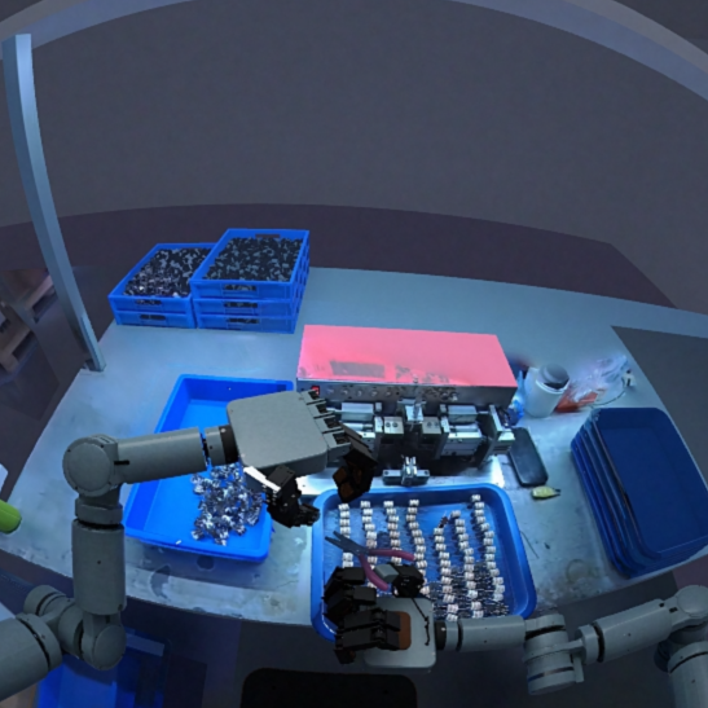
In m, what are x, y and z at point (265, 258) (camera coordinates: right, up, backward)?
(-0.289, 0.315, -1.218)

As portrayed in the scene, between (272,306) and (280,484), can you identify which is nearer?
(280,484)

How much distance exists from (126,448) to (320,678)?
89.6 centimetres

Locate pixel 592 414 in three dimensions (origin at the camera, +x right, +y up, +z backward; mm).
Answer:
(561, -144, -781)

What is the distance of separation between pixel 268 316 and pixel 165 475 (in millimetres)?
818

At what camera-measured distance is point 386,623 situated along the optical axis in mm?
354

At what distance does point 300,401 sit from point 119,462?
0.21m

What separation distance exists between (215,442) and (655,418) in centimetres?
104.8

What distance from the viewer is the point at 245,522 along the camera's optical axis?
0.69 m

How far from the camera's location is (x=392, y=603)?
436 millimetres

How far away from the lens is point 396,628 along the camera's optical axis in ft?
1.17

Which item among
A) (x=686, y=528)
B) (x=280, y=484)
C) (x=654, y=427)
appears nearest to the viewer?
(x=280, y=484)

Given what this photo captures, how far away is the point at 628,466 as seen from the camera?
725 millimetres

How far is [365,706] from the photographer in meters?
0.71

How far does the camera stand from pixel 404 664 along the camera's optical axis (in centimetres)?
35.1

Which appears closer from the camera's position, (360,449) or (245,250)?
(360,449)

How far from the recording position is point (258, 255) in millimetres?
1253
